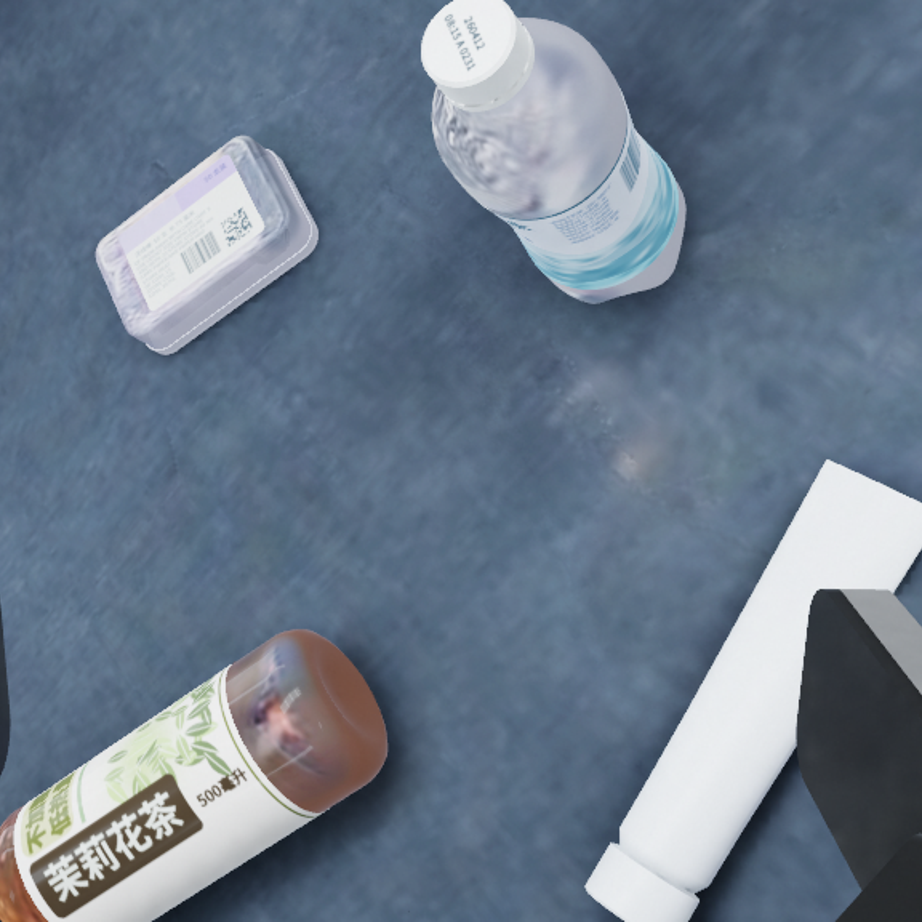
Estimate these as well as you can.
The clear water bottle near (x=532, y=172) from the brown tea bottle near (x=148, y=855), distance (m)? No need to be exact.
0.28 m.
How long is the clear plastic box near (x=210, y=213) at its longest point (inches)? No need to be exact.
4 in.
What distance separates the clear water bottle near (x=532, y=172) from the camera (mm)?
431 mm.
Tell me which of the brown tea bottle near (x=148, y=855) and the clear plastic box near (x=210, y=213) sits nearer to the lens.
The brown tea bottle.
